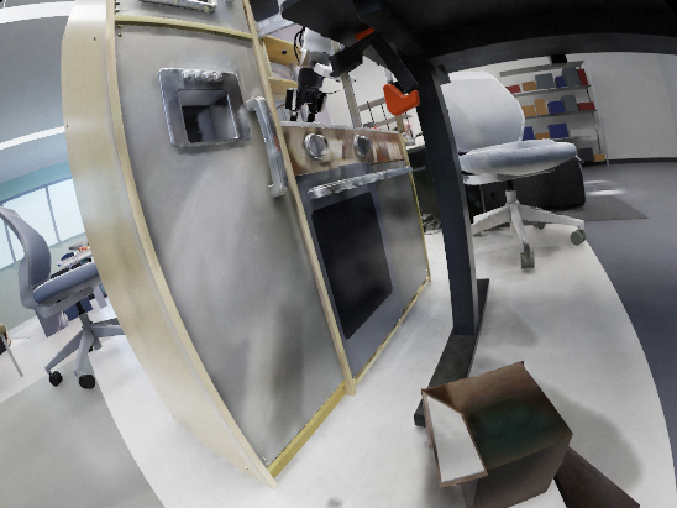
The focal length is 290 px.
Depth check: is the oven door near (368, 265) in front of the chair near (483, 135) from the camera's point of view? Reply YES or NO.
YES
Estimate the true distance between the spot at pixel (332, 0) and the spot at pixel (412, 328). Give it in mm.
771 mm
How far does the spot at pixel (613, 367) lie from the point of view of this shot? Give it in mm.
368 mm
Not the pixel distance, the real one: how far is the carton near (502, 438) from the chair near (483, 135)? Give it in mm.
1355 mm
